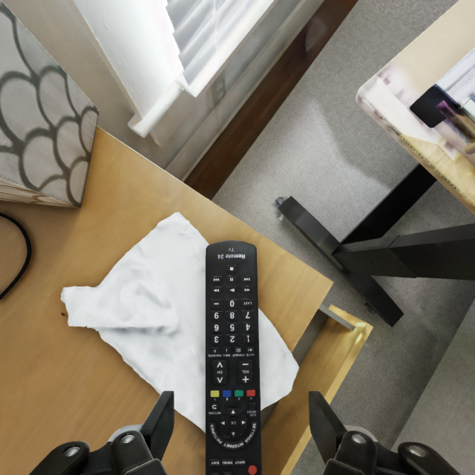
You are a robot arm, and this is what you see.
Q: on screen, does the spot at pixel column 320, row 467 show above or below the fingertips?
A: The spot at pixel column 320, row 467 appears below the fingertips in the shot.
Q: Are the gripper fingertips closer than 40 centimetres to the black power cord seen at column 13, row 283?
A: yep
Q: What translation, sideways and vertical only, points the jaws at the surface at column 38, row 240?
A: Shift it 20.9 centimetres left and 10.9 centimetres up.
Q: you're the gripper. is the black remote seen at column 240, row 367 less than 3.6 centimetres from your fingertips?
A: nope
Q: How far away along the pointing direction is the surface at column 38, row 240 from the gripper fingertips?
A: 8.6 centimetres or so.
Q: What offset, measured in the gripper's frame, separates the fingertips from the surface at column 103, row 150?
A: Head 14.9 centimetres left, 20.9 centimetres up and 8.6 centimetres forward.
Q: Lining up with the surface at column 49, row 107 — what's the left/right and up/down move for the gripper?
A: Move 16.0 centimetres left and 21.3 centimetres up.
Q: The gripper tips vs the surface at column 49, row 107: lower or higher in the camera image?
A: In the camera image, the gripper tips appear lower than the surface at column 49, row 107.
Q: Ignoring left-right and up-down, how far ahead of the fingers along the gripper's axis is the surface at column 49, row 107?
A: Close to 2.4 centimetres.
